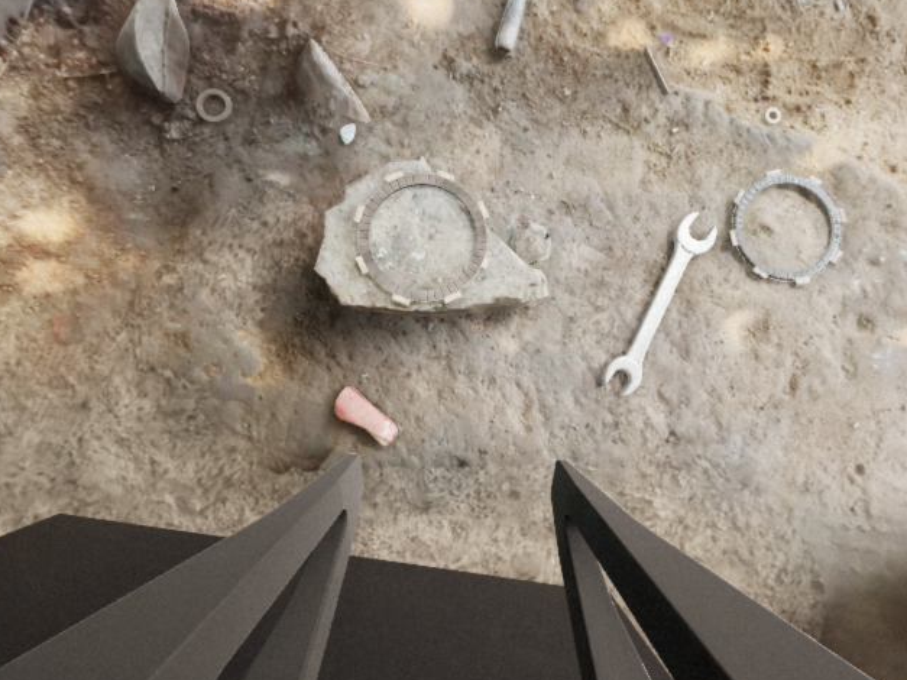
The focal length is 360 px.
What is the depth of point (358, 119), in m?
0.367
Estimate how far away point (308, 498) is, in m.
0.076
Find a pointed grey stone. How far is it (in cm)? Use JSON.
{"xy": [308, 67], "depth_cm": 35.3}
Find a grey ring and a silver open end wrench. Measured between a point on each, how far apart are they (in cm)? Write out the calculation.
Grey ring: pixel (809, 185), depth ≈ 38.4 cm
Silver open end wrench: pixel (635, 363), depth ≈ 37.3 cm
Gap in the image plane ≈ 26.7 cm
Depth gap = 38.4 − 37.3 = 1.1 cm
Total distance = √(gap in the image plane² + depth gap²) = √(26.7² + 1.1²) = 26.7 cm
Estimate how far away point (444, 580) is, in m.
0.306
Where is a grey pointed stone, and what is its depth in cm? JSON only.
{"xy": [167, 48], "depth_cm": 32.5}
